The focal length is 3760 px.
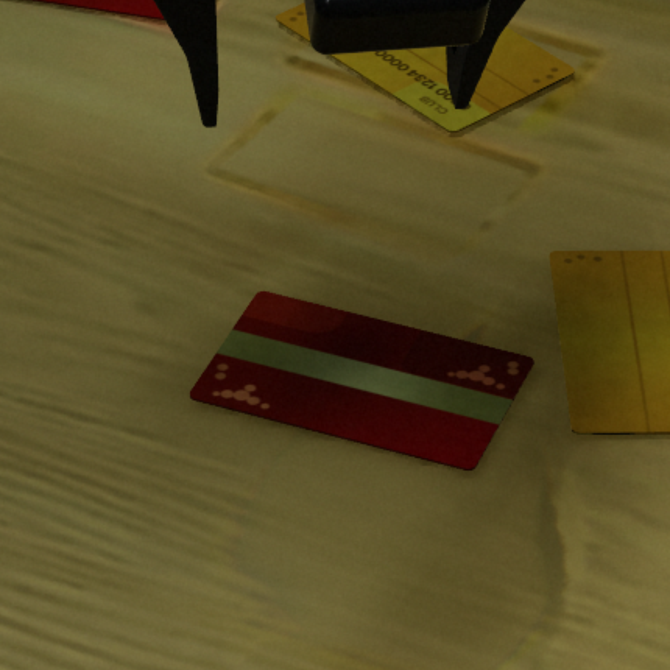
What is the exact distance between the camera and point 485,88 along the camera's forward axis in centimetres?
119.7

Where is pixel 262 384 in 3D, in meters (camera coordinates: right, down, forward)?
(-0.021, 0.014, 1.075)

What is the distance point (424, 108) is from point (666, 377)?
5.96 inches

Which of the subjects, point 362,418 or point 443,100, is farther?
point 443,100

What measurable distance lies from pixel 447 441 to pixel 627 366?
0.208ft

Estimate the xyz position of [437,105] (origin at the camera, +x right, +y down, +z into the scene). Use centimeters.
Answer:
(3.2, -7.3, 118.9)

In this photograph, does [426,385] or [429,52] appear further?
[429,52]

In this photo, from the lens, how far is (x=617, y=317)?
1.103 metres

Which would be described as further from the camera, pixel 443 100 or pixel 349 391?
pixel 443 100

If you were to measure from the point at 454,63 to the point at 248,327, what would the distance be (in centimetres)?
11.7

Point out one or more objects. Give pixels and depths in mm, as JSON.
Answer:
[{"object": "yellow credit card", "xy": [638, 368], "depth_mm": 1084}]

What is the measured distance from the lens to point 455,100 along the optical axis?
3.366 ft

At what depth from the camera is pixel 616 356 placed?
1.089 meters

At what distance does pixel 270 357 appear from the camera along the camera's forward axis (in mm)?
1085

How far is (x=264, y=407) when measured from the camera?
1067 mm

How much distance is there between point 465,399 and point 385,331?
39 millimetres

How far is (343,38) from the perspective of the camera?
2.919 ft

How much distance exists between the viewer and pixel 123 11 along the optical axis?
122.9 cm
